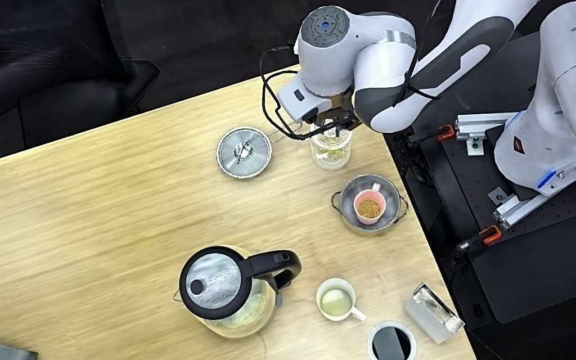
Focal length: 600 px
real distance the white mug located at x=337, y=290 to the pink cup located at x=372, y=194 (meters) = 0.20
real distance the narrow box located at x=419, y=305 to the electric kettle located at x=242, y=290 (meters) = 0.31
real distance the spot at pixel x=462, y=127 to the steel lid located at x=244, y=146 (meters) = 0.48
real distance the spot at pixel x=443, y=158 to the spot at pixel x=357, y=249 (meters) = 0.31
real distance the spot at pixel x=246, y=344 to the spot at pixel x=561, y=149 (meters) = 0.70
